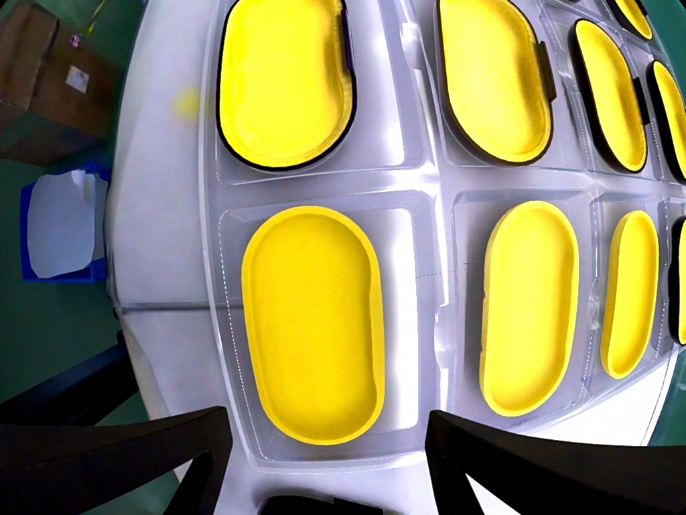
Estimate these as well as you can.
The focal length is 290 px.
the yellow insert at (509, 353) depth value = 9.7 centimetres.
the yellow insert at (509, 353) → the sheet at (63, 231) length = 117.2 centimetres.
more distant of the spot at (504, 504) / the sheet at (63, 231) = The sheet at (63, 231).
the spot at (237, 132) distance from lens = 8.5 centimetres.
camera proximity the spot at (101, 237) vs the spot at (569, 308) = The spot at (569, 308).
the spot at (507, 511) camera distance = 10.9 centimetres.
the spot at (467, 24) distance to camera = 8.6 centimetres.
